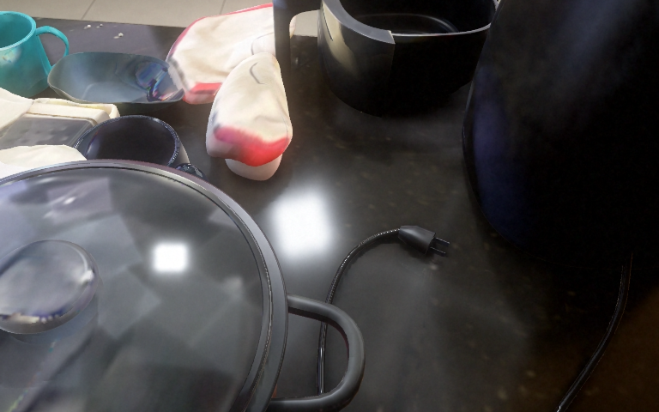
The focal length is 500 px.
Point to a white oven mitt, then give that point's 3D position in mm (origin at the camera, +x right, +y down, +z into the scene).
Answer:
[232, 71], at (-102, -142, 529)

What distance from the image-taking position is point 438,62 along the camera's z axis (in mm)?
524

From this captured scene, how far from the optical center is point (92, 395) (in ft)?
0.634

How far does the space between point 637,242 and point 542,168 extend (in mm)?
102

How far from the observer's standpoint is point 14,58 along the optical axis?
0.510 m

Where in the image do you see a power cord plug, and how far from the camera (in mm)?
(417, 242), 435 mm

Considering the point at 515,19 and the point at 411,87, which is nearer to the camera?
the point at 515,19

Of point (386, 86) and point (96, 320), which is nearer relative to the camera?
point (96, 320)

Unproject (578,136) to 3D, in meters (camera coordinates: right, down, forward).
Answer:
(0.165, -0.046, 0.332)

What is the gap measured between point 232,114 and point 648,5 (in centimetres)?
31.5

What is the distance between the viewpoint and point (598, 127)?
12.65 inches

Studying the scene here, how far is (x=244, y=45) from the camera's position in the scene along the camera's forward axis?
587 mm

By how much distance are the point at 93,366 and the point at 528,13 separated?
1.149 feet

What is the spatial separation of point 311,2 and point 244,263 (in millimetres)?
372

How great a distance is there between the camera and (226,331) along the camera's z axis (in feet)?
0.729

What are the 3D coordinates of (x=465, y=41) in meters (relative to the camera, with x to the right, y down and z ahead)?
(0.139, -0.168, 0.511)

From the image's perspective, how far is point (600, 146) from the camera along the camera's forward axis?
32.8 centimetres

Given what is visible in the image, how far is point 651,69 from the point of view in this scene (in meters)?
0.289

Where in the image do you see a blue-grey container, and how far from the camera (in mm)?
[87, 70], 562 mm

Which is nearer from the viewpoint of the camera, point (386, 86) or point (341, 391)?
point (341, 391)
